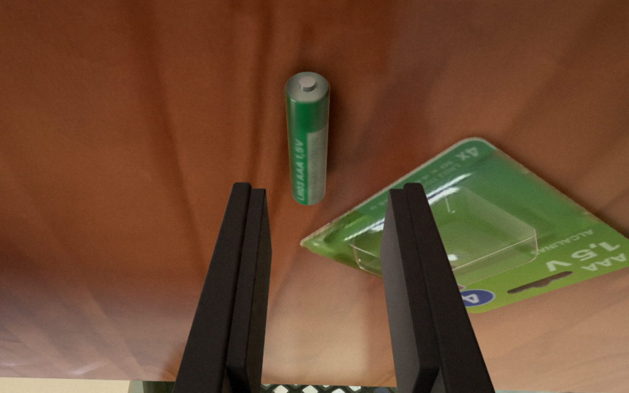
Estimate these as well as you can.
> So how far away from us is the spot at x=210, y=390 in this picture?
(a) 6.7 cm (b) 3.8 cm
a
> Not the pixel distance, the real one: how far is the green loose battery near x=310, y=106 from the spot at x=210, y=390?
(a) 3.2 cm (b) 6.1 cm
b
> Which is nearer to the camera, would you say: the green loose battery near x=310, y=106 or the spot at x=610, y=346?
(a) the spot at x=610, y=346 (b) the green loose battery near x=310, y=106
b
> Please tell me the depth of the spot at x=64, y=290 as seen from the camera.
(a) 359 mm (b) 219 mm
b
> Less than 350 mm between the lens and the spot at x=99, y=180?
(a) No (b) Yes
b
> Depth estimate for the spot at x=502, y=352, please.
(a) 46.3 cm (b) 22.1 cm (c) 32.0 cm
c
